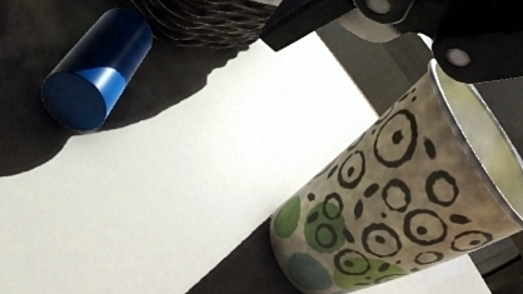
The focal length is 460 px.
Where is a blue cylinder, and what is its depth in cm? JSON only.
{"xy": [76, 101], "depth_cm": 17.9}
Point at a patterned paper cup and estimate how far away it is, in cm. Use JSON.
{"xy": [374, 233], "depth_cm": 18.0}
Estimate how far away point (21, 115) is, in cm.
17.8
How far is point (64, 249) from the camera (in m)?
0.156
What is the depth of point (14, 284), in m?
0.136
